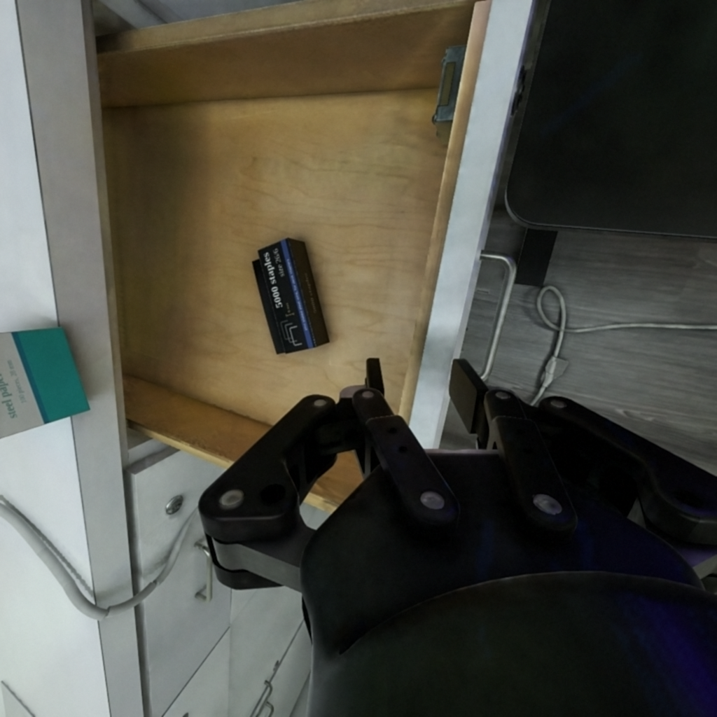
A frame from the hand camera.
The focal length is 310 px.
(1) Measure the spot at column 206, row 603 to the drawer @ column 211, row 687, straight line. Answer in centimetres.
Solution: 22.7 centimetres.
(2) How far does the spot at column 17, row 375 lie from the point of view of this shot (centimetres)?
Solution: 22.5 centimetres.
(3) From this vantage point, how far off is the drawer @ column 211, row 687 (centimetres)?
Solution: 59.7 centimetres.
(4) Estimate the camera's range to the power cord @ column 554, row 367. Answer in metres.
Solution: 0.878 metres.
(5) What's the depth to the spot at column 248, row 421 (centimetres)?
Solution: 40.3 centimetres.
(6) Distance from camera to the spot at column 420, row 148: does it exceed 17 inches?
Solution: No.
